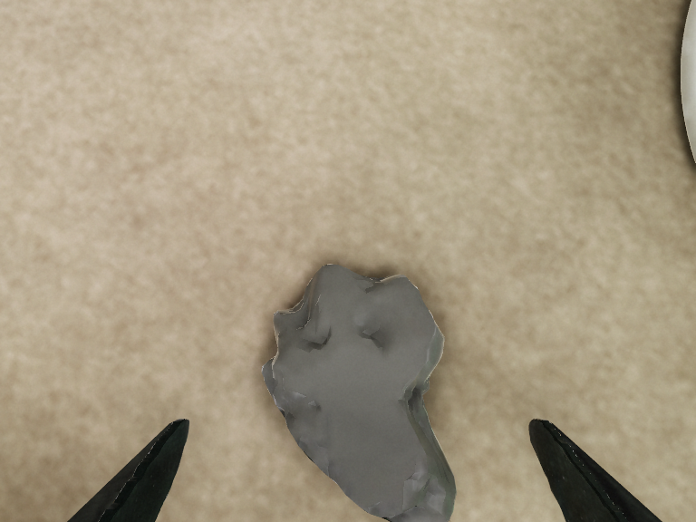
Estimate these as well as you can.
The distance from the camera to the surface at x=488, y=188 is 12.3 cm.
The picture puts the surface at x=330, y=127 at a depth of 12.6 cm.
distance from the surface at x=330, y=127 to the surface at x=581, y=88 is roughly 11.1 cm
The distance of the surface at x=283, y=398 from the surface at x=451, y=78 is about 14.5 cm.
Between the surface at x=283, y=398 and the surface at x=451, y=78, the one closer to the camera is the surface at x=283, y=398.
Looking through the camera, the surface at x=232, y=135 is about 12.5 cm away.
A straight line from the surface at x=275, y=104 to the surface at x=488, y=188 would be 9.8 cm long.
